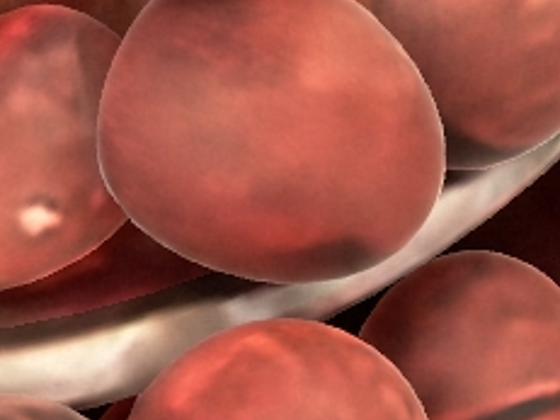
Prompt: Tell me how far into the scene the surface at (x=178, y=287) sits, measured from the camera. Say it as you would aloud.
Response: one hundred seventy-three millimetres

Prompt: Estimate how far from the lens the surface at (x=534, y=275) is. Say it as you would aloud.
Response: one hundred eighty-eight millimetres

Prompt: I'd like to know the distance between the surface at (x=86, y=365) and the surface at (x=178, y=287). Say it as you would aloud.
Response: thirteen millimetres

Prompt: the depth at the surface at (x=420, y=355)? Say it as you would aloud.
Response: one hundred eighty-two millimetres

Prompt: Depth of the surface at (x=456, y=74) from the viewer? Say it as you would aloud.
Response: one hundred seventy-one millimetres

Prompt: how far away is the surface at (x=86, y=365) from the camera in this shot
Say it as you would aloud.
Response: one hundred sixty-nine millimetres

